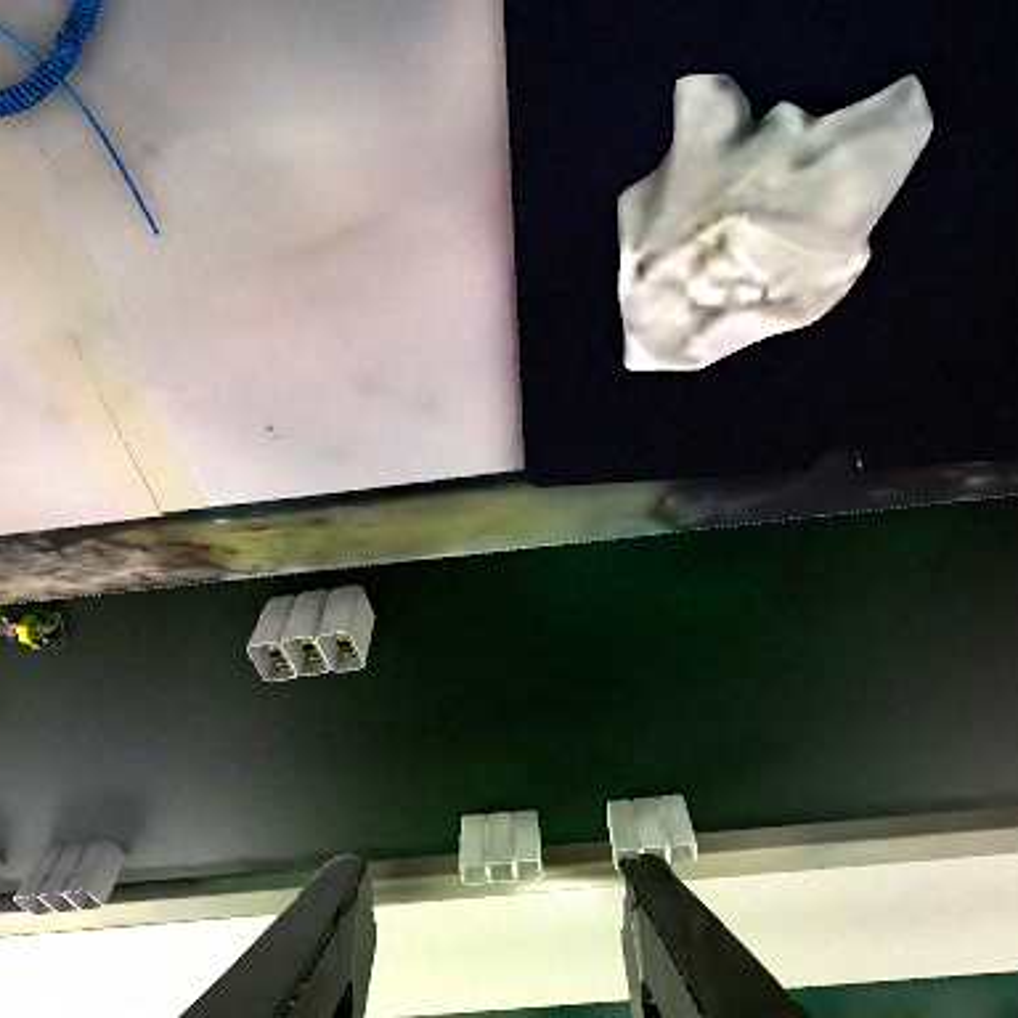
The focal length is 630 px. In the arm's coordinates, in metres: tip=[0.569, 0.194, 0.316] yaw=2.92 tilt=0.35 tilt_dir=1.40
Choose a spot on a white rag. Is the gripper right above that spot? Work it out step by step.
White rag: at (725, 202)
Going straight down, the gripper lands at: (492, 299)
Error right in the image ≈ 0.109 m
Error up in the image ≈ 0.047 m
Image right, in the arm's axes = (cos(yaw), sin(yaw)) = (cos(2.92), sin(2.92)) = (-0.976, 0.220)
Image up, in the arm's axes = (-sin(yaw), cos(yaw)) = (-0.220, -0.976)
Move = error right · image right + error up · image up = 0.109 · (-0.976, 0.220) + 0.047 · (-0.220, -0.976) = (-0.117, -0.022) m
New position = tip + move = (0.569, 0.194) + (-0.117, -0.022) = (0.452, 0.172) m
Length of the move = √((-0.117)² + (-0.022)²) = 0.119 m
Lined up (within 0.02 m)? 0.119 ≥ 0.02, so no
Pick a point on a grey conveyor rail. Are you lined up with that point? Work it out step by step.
Grey conveyor rail: at (502, 520)
Going straight down, the gripper lands at: (492, 299)
Error right in the image ≈ 0.004 m
Error up in the image ≈ -0.139 m
Image right, in the arm's axes = (cos(yaw), sin(yaw)) = (cos(2.92), sin(2.92)) = (-0.976, 0.220)
Image up, in the arm's axes = (-sin(yaw), cos(yaw)) = (-0.220, -0.976)
Move = error right · image right + error up · image up = 0.004 · (-0.976, 0.220) + (-0.139) · (-0.220, -0.976) = (0.027, 0.137) m
New position = tip + move = (0.569, 0.194) + (0.027, 0.137) = (0.596, 0.331) m
Length of the move = √(0.027² + 0.137²) = 0.140 m
Lined up (within 0.02 m)? 0.140 ≥ 0.02, so no
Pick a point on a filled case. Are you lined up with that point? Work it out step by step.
Filled case: at (269, 624)
Going straight down, the gripper lands at: (492, 299)
Error right in the image ≈ -0.158 m
Error up in the image ≈ -0.215 m
Image right, in the arm's axes = (cos(yaw), sin(yaw)) = (cos(2.92), sin(2.92)) = (-0.976, 0.220)
Image up, in the arm's axes = (-sin(yaw), cos(yaw)) = (-0.220, -0.976)
Move = error right · image right + error up · image up = -0.158 · (-0.976, 0.220) + (-0.215) · (-0.220, -0.976) = (0.202, 0.175) m
New position = tip + move = (0.569, 0.194) + (0.202, 0.175) = (0.771, 0.369) m
Length of the move = √(0.202² + 0.175²) = 0.267 m
Lined up (within 0.02 m)? 0.267 ≥ 0.02, so no
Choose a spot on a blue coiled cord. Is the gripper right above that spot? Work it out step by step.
Blue coiled cord: at (70, 43)
Going straight down, the gripper lands at: (492, 299)
Error right in the image ≈ -0.173 m
Error up in the image ≈ 0.108 m
Image right, in the arm's axes = (cos(yaw), sin(yaw)) = (cos(2.92), sin(2.92)) = (-0.976, 0.220)
Image up, in the arm's axes = (-sin(yaw), cos(yaw)) = (-0.220, -0.976)
Move = error right · image right + error up · image up = -0.173 · (-0.976, 0.220) + 0.108 · (-0.220, -0.976) = (0.145, -0.143) m
New position = tip + move = (0.569, 0.194) + (0.145, -0.143) = (0.714, 0.051) m
Length of the move = √(0.145² + (-0.143)²) = 0.204 m
Lined up (within 0.02 m)? 0.204 ≥ 0.02, so no
